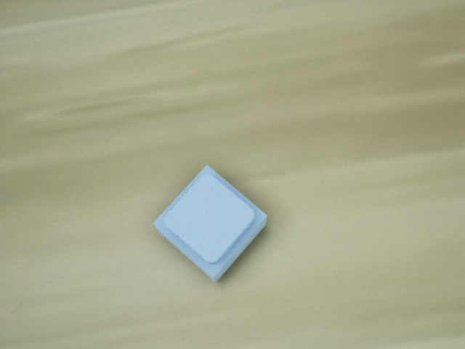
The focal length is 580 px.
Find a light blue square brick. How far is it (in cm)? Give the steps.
Pixel: (223, 235)
Edge pixels: (179, 194), (243, 250)
Apparent size = sqrt((243 - 179)**2 + (250 - 194)**2) = 85 px
Physical size ~ 3.4 cm
Distance = focal length * physical size / apparent size = 580 * 3.4 / 85 = 23.2 cm
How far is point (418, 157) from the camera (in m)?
0.250
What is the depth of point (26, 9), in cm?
27.4
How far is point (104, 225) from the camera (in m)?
0.245
